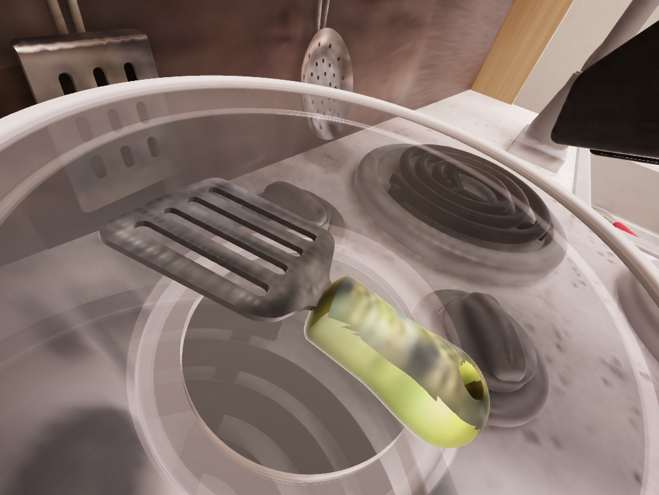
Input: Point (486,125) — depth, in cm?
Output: approximately 35.6 centimeters
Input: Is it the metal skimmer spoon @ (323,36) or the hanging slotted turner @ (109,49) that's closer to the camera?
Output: the hanging slotted turner
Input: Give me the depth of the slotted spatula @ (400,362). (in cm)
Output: approximately 5.9 centimeters
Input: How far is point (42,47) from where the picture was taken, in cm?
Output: approximately 7.2 centimeters
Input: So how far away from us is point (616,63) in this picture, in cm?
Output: approximately 4.9 centimeters
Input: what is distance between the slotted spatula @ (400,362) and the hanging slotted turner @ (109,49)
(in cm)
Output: approximately 11.0 centimeters
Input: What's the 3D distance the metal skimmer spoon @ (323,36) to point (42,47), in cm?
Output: approximately 11.5 centimeters
